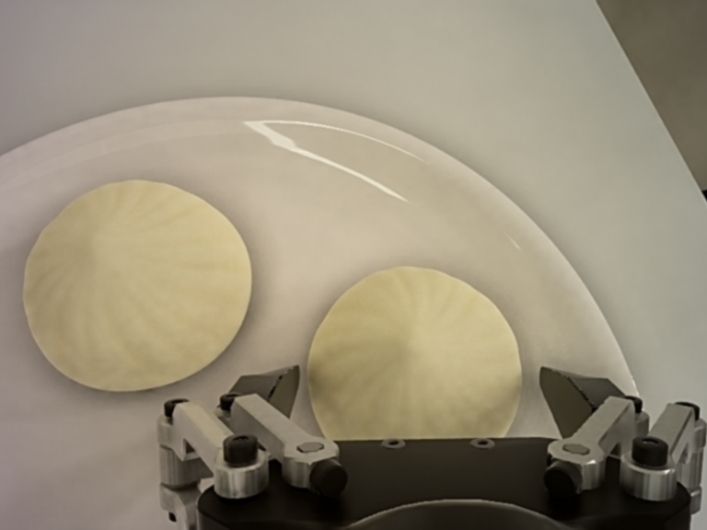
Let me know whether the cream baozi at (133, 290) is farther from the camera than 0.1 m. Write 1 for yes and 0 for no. 1
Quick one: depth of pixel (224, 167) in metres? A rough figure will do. Roughly 0.28 m.
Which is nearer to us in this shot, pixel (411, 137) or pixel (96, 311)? Pixel (96, 311).
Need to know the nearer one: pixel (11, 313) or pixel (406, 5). Pixel (11, 313).
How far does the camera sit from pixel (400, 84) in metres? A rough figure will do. Roughly 0.31 m.
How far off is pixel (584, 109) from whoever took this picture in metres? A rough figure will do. Roughly 0.30 m.
